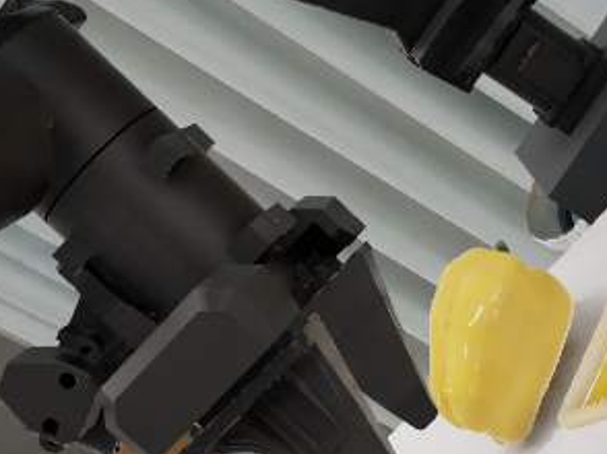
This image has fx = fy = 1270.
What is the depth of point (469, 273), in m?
0.65
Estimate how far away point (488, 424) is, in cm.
64.7
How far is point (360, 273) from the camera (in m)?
0.51
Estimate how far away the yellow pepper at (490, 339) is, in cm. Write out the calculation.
Real size ~ 9.3 cm
Endpoints: (455, 426), (522, 262)
Apparent size = sqrt((522 - 455)**2 + (426 - 262)**2) = 177 px
Depth = focal length * real size / apparent size = 1270 * 9.3 / 177 = 66.7 cm
